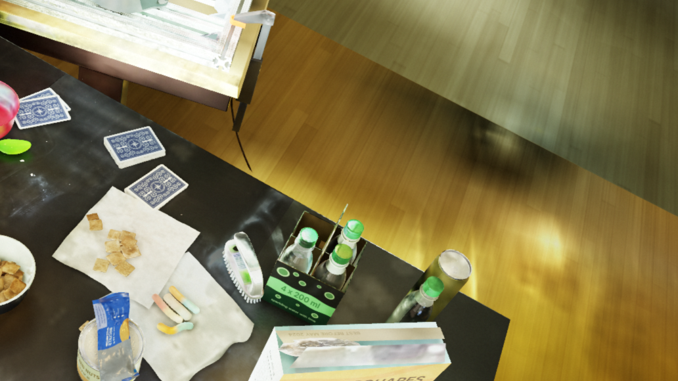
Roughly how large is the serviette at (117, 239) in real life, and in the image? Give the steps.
Physical size ≈ 16.4 cm
Opposite edges: (82, 219), (172, 271)
Size in the image = √((172 - 82)² + (271 - 219)²) = 104 px
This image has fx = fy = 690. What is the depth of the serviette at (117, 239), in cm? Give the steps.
Distance from the camera = focal length × physical size / size in the image = 690 × 16.4 / 104 = 108.8 cm
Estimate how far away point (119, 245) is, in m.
1.065
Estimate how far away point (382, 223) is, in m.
2.284
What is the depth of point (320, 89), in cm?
261.6
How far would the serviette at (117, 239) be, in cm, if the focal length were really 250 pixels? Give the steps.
Distance from the camera = focal length × physical size / size in the image = 250 × 16.4 / 104 = 39.4 cm
